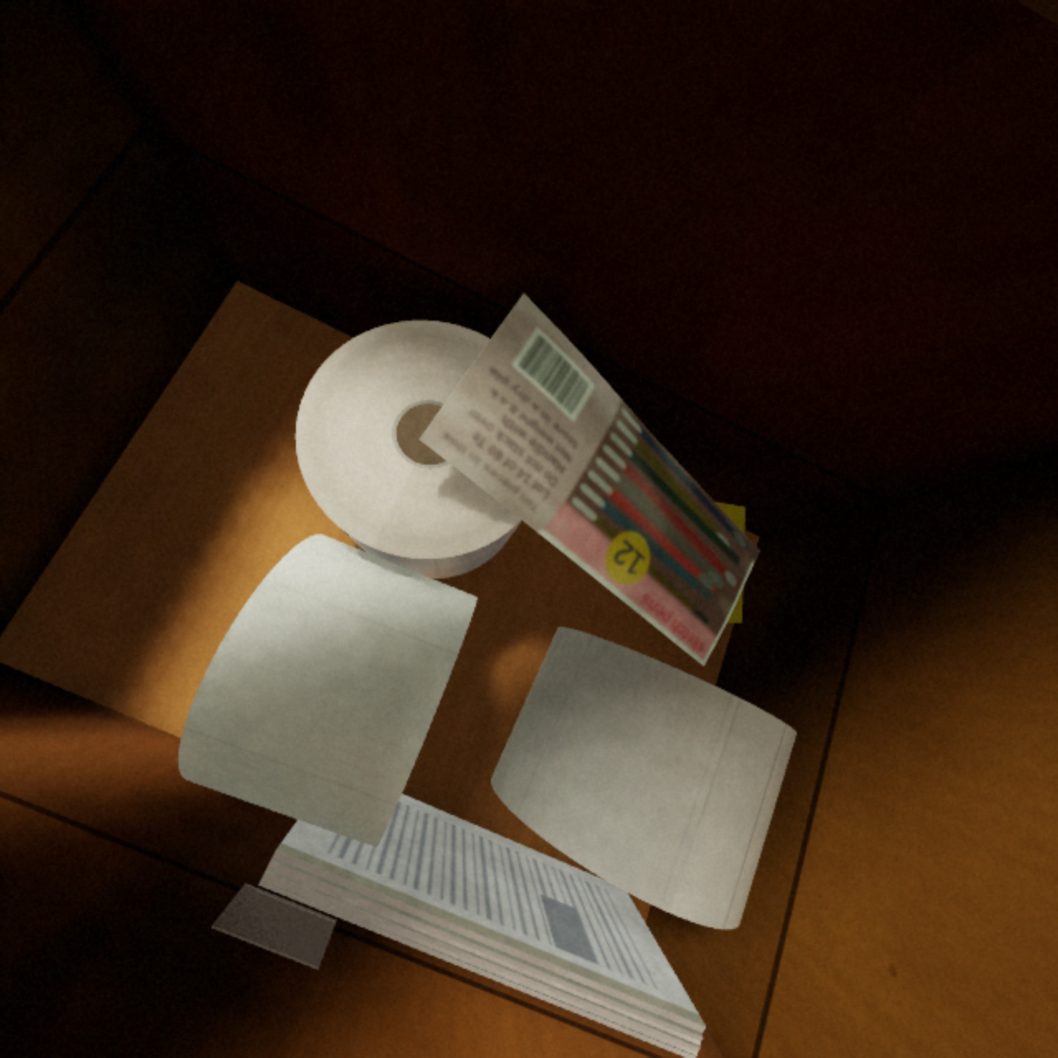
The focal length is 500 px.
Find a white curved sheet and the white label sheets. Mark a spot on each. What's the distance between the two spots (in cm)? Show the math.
White curved sheet: pixel (285, 729), depth ≈ 14.9 cm
White label sheets: pixel (518, 961), depth ≈ 16.1 cm
Offset in the image plane ≈ 10.6 cm
Depth offset = 16.1 - 14.9 = 1.2 cm
Total distance = √(offset in the image plane² + depth offset²) = √(10.6² + 1.2²) = 10.7 cm
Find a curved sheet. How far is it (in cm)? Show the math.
Location: (688, 814)
Edge pixels: (603, 877), (692, 676)
Size in the image = √((692 - 603)² + (877 - 676)²) = 220 px
True size ≈ 6.8 cm
Distance = focal length × true size / size in the image = 500 × 6.8 / 220 = 15.5 cm
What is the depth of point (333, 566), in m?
0.176
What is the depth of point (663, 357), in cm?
18.6
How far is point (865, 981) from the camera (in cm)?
14.1
